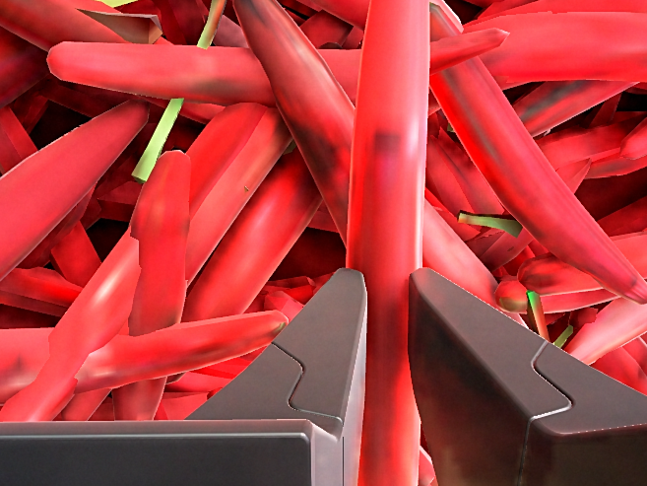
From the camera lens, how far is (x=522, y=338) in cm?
7.6

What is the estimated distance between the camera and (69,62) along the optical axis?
0.417ft

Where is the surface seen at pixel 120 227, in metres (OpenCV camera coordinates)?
(-0.060, -0.005, 0.184)

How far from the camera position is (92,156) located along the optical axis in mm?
137

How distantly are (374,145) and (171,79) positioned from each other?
0.201 ft

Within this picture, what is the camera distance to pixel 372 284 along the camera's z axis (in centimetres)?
10.3

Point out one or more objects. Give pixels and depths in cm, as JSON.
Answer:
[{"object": "chili", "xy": [523, 187], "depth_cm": 15.7}]

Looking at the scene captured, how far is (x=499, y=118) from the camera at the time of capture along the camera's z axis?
15.1 centimetres

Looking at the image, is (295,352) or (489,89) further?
(489,89)

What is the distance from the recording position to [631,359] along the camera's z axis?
0.193 m

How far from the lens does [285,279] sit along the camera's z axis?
0.188 meters

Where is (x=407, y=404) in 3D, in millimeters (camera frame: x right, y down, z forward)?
(15, 28, 108)

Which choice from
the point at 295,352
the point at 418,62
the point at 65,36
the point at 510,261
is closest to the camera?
the point at 295,352

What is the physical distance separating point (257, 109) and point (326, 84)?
0.059 ft

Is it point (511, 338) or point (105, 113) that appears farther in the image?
point (105, 113)

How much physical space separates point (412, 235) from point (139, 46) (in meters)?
0.077

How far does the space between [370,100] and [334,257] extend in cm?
10.1

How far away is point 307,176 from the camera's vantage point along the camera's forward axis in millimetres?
158
